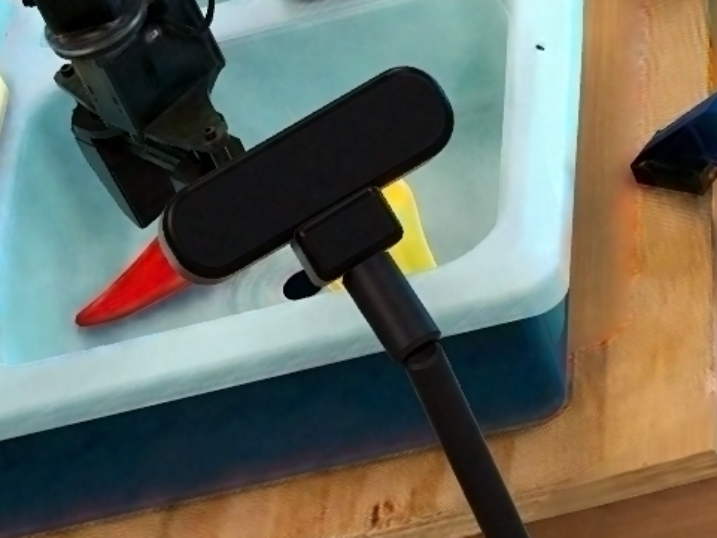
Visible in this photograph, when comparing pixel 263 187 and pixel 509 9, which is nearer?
pixel 263 187

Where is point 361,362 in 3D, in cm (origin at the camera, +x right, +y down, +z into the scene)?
(0.1, 3.4, 164.3)

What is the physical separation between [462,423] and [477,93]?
513 mm

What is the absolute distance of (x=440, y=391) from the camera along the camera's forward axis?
126.9 centimetres

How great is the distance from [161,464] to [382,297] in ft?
1.421

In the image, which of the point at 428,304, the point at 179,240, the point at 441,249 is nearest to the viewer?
the point at 179,240

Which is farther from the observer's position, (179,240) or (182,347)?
(182,347)

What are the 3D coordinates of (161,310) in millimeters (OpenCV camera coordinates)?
(-76, 16, 1755)

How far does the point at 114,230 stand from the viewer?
1.804 m

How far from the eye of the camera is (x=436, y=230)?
173.2cm

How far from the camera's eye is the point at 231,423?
166.8 cm

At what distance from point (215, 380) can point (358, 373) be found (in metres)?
0.055

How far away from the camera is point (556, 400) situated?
5.441ft

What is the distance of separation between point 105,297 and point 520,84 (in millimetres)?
190

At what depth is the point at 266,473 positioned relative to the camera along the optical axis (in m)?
1.686

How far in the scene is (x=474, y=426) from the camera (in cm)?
128.2

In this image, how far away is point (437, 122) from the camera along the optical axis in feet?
4.192
